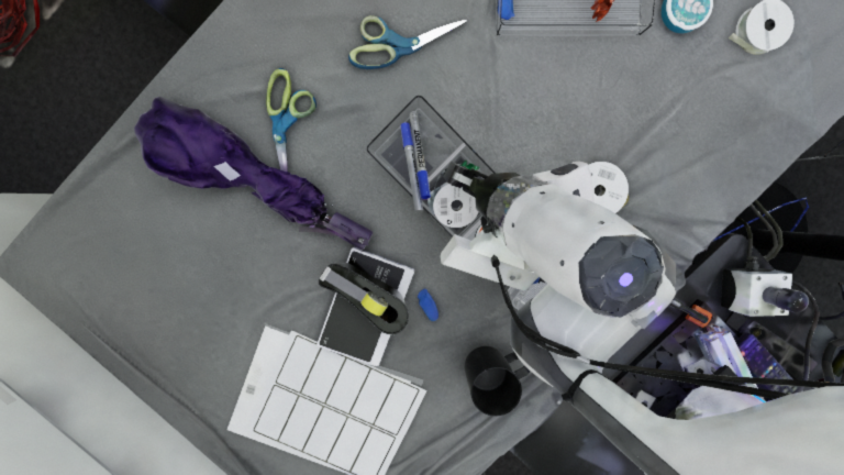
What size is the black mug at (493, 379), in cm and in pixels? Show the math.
Real size ~ 11.1 cm
Endpoints: (485, 414), (500, 351)
Apparent size = sqrt((500 - 485)**2 + (414 - 351)**2) = 65 px
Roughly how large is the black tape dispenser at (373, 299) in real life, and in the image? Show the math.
Real size ~ 15.8 cm
Endpoints: (328, 265), (406, 324)
Apparent size = sqrt((406 - 328)**2 + (324 - 265)**2) = 98 px
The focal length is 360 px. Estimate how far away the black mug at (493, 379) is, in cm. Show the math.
Distance from the camera = focal length * real size / apparent size = 360 * 11.1 / 65 = 61.5 cm
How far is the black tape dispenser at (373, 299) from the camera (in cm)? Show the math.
Distance from the camera = focal length * real size / apparent size = 360 * 15.8 / 98 = 58.0 cm
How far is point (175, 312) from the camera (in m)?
0.66
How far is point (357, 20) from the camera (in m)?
0.62
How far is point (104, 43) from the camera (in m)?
1.29
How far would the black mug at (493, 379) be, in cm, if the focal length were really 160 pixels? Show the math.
Distance from the camera = focal length * real size / apparent size = 160 * 11.1 / 65 = 27.3 cm
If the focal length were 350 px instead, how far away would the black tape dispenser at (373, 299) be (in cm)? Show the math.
Distance from the camera = focal length * real size / apparent size = 350 * 15.8 / 98 = 56.4 cm
